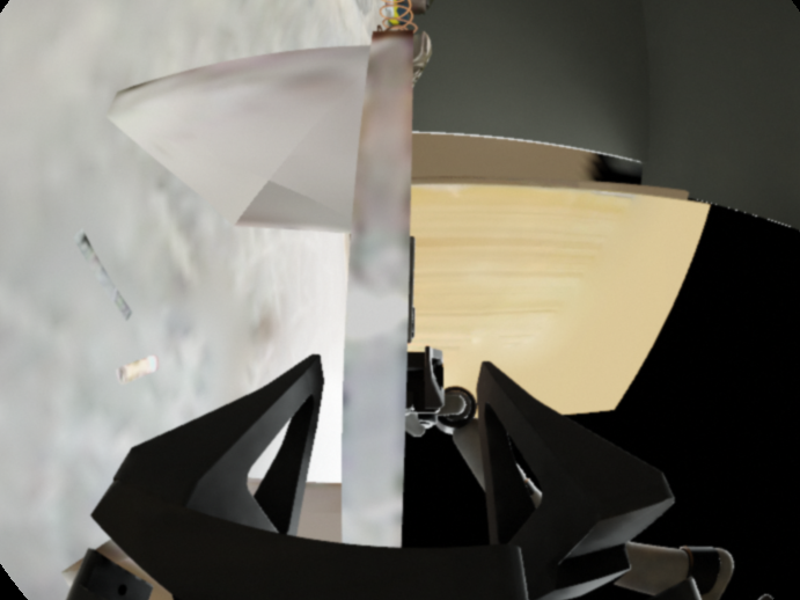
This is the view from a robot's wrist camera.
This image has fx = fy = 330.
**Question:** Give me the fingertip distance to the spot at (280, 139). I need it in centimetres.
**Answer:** About 16.2 centimetres straight-line.

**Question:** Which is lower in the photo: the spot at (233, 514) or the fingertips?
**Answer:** The spot at (233, 514) is lower in the photo.

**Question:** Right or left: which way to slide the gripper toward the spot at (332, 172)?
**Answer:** left

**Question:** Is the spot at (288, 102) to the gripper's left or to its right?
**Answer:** Left, judging by the image.

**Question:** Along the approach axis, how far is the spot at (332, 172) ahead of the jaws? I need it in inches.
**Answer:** Roughly 6.0 inches ahead of the tips.

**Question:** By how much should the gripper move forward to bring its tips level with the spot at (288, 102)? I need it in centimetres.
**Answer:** Close to 9.0 centimetres.

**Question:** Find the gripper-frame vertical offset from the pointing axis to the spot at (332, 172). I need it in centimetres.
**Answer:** You'd move 4.8 centimetres up.

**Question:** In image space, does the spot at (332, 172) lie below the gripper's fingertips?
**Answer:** No.

